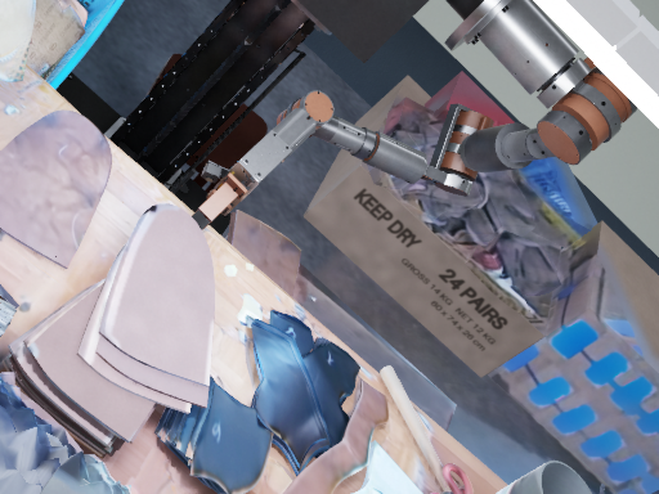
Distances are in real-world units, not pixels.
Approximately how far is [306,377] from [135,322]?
311 millimetres

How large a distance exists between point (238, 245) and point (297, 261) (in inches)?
6.03

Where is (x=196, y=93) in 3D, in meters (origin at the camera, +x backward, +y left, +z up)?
(-2.066, 0.248, 0.287)

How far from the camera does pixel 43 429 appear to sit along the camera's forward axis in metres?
1.26

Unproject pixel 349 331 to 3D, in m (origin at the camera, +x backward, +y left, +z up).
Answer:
(-2.319, -0.042, -0.176)

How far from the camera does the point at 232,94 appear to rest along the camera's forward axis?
2078 mm

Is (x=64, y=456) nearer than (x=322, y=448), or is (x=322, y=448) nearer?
(x=64, y=456)

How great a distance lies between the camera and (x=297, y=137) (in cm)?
173.3

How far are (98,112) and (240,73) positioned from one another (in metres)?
0.40

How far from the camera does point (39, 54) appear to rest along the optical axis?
1.97m

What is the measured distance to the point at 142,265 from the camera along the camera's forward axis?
1.50 m

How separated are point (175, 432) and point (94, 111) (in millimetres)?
1047

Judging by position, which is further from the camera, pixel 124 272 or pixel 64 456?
pixel 124 272

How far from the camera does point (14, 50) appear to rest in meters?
1.51

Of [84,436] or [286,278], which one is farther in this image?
[286,278]

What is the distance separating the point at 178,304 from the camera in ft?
4.94

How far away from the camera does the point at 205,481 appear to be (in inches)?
56.05
